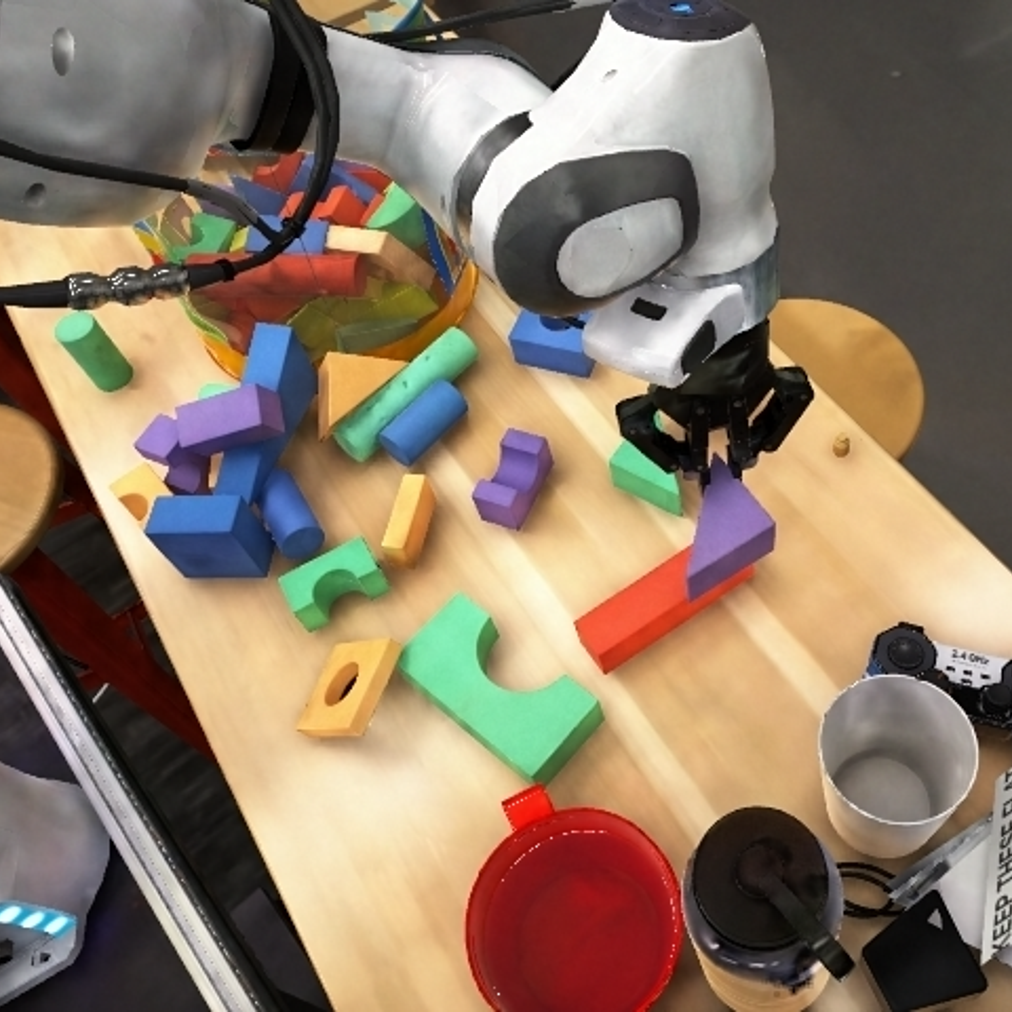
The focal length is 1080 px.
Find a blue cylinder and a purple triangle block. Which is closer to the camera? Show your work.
Blue cylinder: pixel (407, 448), depth ≈ 95.4 cm
Purple triangle block: pixel (728, 549), depth ≈ 73.8 cm
Compare the depths: 73.8 < 95.4
Closer: purple triangle block
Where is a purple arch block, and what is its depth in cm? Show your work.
Position in the image: (526, 483)
Endpoints: (490, 522), (534, 434)
Apparent span = sqrt((534 - 490)^2 + (522 - 434)^2) = 98 px
Physical span ≈ 8.5 cm
Depth = focal length * physical span / apparent span = 1080 * 8.5 / 98 = 93.7 cm
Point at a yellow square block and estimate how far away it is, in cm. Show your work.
Position in the image: (382, 663)
Endpoints: (327, 735), (374, 638)
Apparent span = sqrt((374 - 327)^2 + (735 - 638)^2) = 108 px
Physical span ≈ 7.9 cm
Depth = focal length * physical span / apparent span = 1080 * 7.9 / 108 = 79.0 cm
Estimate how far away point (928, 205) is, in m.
2.51
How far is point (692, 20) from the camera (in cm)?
51.2
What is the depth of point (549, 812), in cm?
72.5
